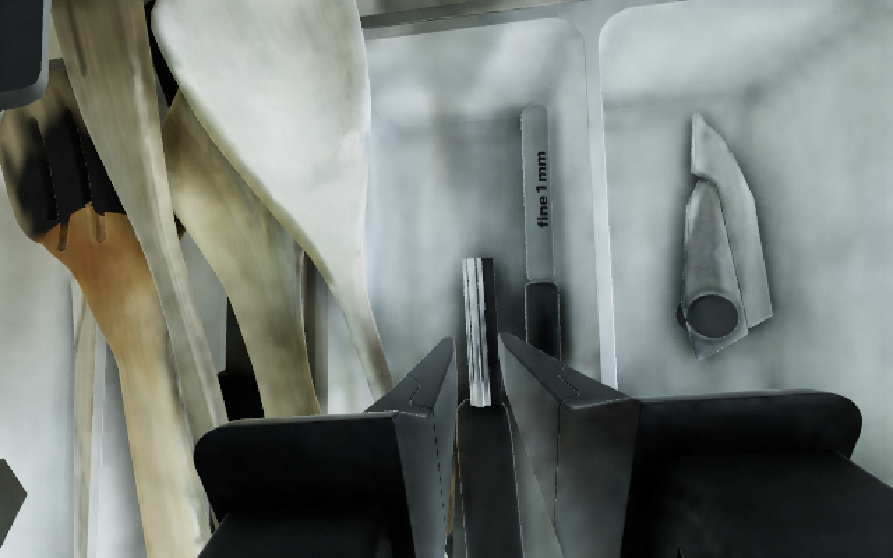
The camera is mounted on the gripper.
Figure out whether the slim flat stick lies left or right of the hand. right
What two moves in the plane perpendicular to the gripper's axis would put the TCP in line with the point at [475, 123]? right 0.2 cm, up 9.2 cm
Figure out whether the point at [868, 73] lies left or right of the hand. right
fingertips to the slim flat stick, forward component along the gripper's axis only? 0.8 cm
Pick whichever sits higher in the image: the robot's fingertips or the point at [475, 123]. the point at [475, 123]
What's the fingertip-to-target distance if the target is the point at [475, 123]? 10.8 cm
